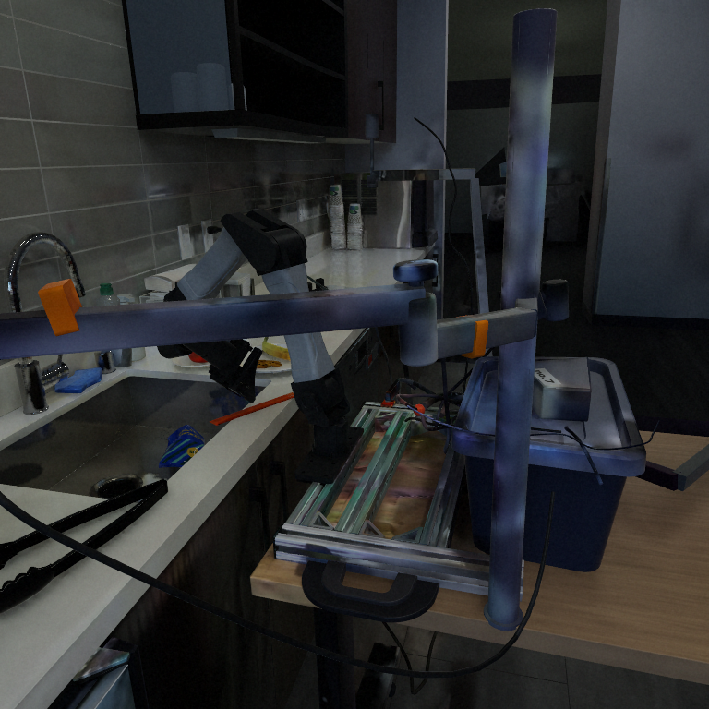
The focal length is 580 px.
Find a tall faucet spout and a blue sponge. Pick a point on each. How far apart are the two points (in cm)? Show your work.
Tall faucet spout: at (42, 238), depth ≈ 129.1 cm
Blue sponge: at (93, 378), depth ≈ 143.6 cm
Offset in the image plane ≈ 31.8 cm
Depth offset = 143.6 - 129.1 = 14.5 cm
Total distance = sqrt(offset in the image plane^2 + depth offset^2) = sqrt(31.8^2 + 14.5^2) = 34.9 cm
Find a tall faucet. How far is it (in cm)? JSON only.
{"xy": [35, 404], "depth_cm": 127.4}
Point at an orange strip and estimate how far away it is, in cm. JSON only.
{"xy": [233, 416], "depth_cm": 123.6}
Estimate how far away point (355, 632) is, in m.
1.79
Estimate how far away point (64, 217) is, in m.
1.44
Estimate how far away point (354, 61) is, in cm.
262.2
